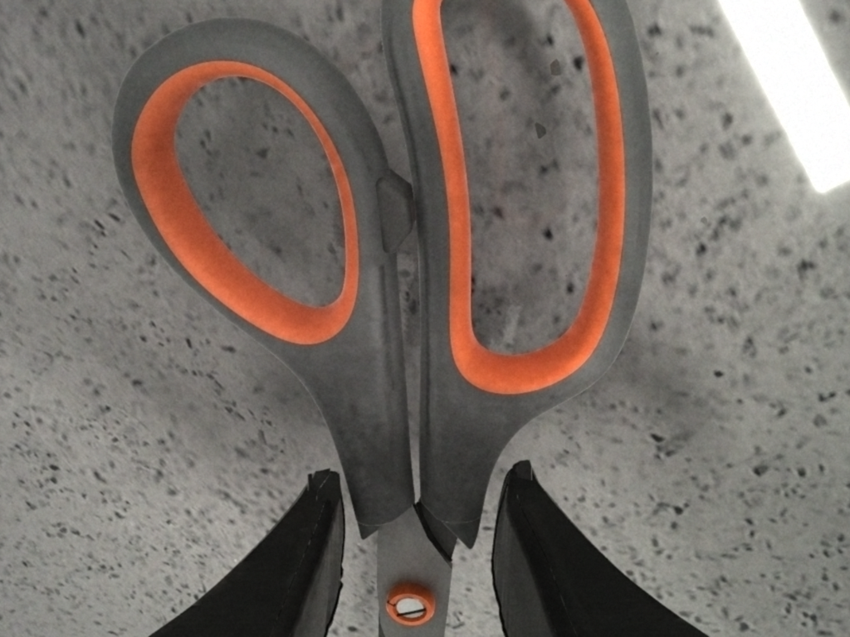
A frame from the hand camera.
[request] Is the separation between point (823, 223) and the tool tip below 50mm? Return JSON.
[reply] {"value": false}
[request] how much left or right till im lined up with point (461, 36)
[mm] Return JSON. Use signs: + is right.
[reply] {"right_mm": 9}
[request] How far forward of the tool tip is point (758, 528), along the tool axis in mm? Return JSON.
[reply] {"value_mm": 25}
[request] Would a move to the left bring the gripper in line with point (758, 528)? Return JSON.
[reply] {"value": false}
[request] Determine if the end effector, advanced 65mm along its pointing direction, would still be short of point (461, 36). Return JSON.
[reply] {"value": false}
